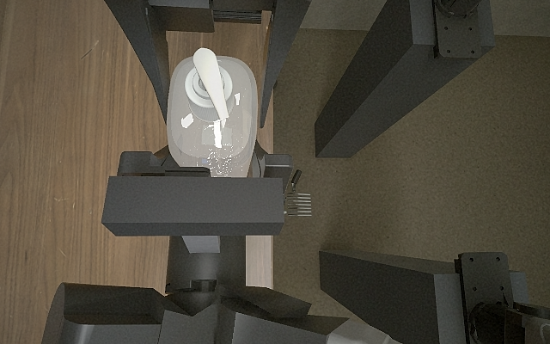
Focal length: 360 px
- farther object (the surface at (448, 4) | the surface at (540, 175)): The surface at (540, 175)
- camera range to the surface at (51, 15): 0.5 metres
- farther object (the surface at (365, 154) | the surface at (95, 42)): The surface at (365, 154)
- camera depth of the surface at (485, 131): 1.5 metres
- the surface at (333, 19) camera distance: 1.5 metres
